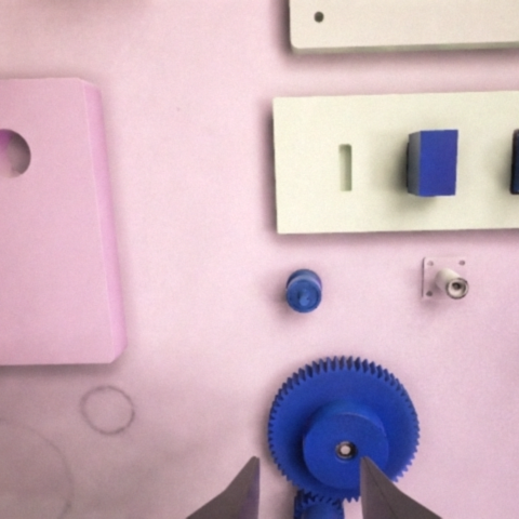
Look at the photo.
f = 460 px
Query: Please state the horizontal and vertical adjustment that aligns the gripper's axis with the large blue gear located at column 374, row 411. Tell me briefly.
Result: About 0.027 m right and 0.013 m up.
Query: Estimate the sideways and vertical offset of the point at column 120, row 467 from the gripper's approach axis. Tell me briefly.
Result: The gripper should go 0.083 m left and 0.017 m down.
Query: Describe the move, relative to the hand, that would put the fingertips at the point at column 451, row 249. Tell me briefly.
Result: 0.057 m right, 0.077 m up and 0.025 m forward.
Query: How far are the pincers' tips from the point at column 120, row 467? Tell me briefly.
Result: That's about 0.100 m.
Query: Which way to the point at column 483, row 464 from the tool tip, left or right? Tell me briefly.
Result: From what I can see, right.
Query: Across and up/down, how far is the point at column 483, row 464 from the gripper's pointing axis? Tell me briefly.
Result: Go 0.077 m right and 0.014 m down.
